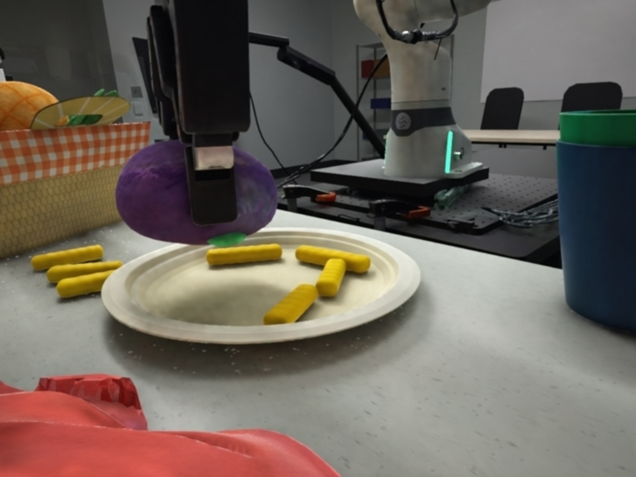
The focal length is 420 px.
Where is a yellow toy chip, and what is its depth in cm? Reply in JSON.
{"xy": [304, 301], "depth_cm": 20.7}
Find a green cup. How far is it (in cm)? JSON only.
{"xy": [620, 128], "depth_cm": 16.2}
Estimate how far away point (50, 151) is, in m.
0.34
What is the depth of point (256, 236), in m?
0.32
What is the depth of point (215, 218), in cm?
20.2
